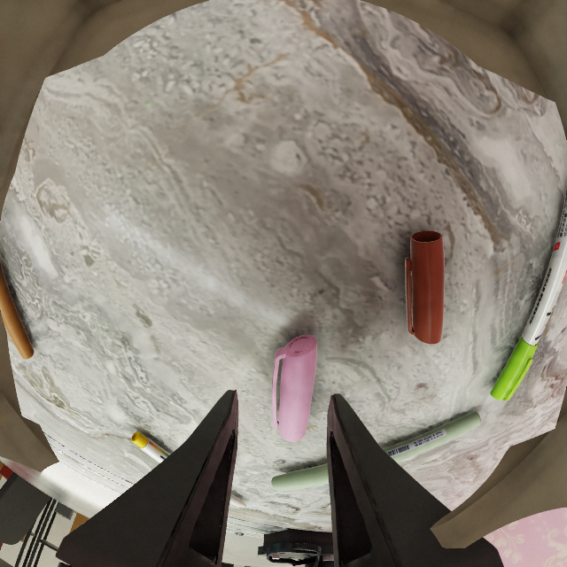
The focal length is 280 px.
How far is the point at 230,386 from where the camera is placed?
0.12 meters

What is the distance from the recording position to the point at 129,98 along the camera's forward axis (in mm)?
66

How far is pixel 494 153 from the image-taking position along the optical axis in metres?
0.07

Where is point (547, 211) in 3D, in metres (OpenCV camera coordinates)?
(0.112, -0.031, 0.077)

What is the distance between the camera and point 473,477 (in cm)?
19.7

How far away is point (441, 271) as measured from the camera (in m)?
0.08

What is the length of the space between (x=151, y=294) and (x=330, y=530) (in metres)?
0.37

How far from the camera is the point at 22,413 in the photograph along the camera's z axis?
0.17 metres

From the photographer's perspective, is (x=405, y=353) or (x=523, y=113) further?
(x=405, y=353)

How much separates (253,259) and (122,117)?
0.07m

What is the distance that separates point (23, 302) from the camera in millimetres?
103

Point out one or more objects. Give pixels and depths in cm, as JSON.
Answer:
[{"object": "reddish-brown pen cap", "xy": [426, 331], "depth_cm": 8.9}, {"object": "white pen", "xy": [559, 253], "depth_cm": 7.7}, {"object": "pale green pen cap", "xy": [285, 485], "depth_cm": 14.5}, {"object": "pink pen cap", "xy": [291, 410], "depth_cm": 10.6}, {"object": "bright green pen cap", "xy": [515, 373], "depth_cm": 10.3}]

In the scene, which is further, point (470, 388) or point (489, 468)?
point (489, 468)

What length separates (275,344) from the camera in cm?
10.7

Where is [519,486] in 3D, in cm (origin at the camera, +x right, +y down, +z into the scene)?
(1.3, 1.1, 0.8)

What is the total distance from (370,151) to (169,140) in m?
0.06

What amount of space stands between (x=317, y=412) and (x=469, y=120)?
14.0cm

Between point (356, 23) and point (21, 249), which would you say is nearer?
point (356, 23)
